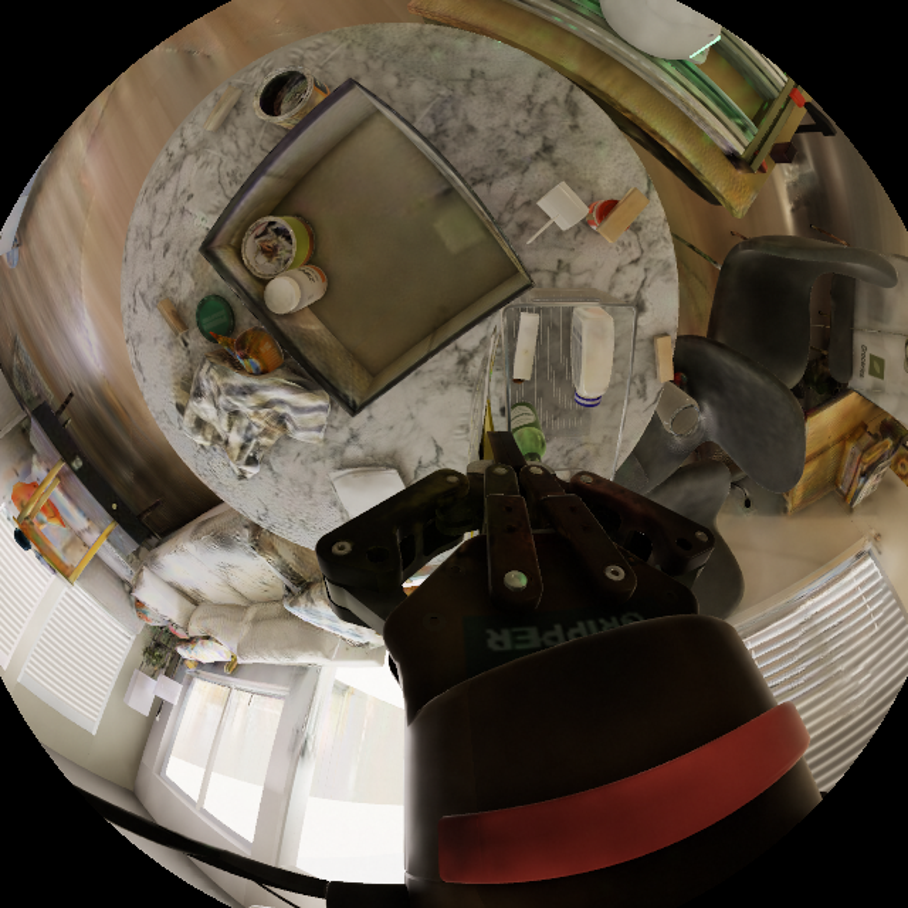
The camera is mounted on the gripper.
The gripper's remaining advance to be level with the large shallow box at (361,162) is 32 cm.
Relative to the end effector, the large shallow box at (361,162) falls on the left.
